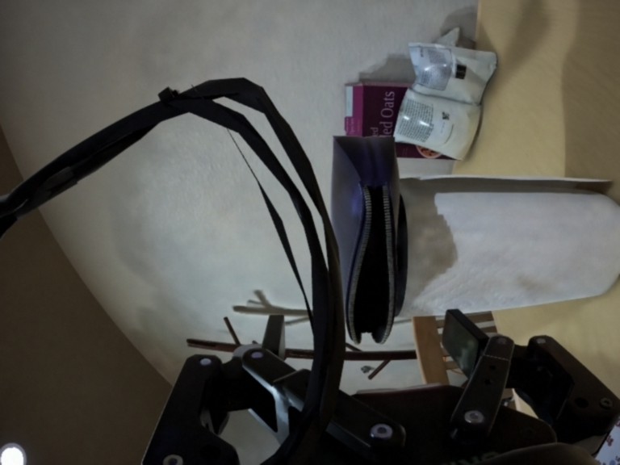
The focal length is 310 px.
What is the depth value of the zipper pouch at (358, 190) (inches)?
About 8.0 inches.
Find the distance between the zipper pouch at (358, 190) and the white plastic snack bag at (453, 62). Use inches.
About 20.2 inches.
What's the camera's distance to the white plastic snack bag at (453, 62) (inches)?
About 20.2 inches.
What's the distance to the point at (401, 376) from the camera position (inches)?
About 68.1 inches.
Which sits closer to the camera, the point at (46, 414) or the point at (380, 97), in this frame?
The point at (380, 97).
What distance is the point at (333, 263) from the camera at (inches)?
About 2.7 inches.
